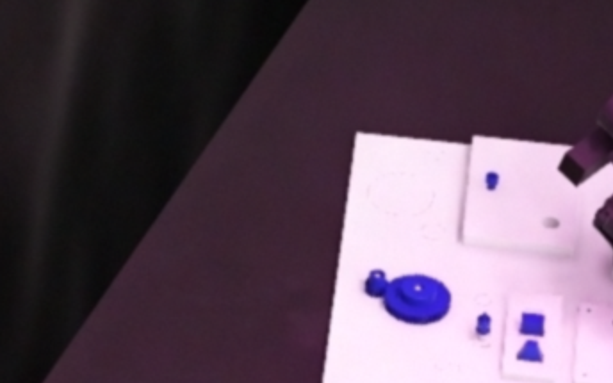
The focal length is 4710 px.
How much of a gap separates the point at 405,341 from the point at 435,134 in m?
0.314

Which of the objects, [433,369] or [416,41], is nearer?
[433,369]

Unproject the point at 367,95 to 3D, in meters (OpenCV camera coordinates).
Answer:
(0.060, -0.094, 4.623)

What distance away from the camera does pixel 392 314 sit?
4.359 m

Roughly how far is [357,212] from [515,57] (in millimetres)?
305

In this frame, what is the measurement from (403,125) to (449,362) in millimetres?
352

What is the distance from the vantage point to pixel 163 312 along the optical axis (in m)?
4.356

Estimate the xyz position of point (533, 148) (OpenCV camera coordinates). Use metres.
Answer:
(0.219, -0.041, 4.543)

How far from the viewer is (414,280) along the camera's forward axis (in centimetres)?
437.2

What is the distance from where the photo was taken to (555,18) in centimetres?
473.6

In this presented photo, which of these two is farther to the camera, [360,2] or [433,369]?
[360,2]

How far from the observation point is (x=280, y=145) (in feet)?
14.944

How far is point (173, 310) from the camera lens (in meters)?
4.359

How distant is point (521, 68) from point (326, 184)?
0.899 feet

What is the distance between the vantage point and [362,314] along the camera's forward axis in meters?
4.362

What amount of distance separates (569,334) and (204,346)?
33.9cm

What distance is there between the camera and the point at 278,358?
4317mm

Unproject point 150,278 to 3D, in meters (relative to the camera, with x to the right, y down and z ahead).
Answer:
(-0.145, 0.081, 4.392)

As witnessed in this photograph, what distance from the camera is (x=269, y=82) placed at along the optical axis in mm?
4628

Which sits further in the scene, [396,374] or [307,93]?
[307,93]

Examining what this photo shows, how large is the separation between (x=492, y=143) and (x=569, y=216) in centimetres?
12.5
